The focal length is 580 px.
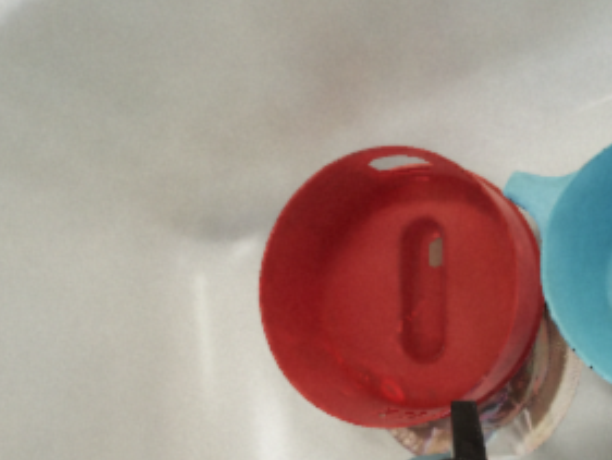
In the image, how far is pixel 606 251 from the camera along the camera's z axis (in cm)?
23.2

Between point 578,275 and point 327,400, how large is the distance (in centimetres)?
12.0

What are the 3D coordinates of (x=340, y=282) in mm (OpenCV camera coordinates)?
(21, 29, 313)

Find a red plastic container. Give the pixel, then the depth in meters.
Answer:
(343, 249), 0.315 meters

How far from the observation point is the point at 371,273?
305mm

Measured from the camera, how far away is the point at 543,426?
0.243 meters

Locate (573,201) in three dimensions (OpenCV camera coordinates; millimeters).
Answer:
(101, -11, 206)

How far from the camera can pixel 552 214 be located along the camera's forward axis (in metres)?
0.202

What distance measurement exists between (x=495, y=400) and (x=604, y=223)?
0.120 meters

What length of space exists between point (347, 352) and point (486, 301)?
79 mm

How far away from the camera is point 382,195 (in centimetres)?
30.6

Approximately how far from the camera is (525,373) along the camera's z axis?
0.287 m

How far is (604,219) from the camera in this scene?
22.2 centimetres

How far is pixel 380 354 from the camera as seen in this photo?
296 mm
